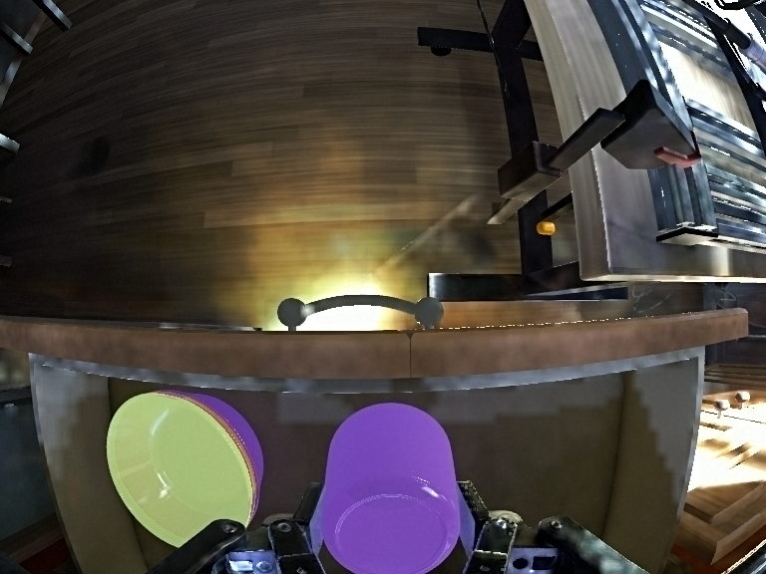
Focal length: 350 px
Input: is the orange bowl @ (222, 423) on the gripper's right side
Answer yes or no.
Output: No.
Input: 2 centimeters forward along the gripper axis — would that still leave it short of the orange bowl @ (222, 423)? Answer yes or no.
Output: Yes.
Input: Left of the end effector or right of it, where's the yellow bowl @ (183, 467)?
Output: Left.
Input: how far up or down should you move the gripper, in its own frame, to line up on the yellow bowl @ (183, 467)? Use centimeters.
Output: Down by 3.8 centimeters.
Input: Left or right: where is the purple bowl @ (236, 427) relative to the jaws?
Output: Left.
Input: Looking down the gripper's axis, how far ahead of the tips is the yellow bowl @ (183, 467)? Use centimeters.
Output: About 8.2 centimeters.
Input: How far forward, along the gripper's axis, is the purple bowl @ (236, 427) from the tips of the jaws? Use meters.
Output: About 0.062 meters.
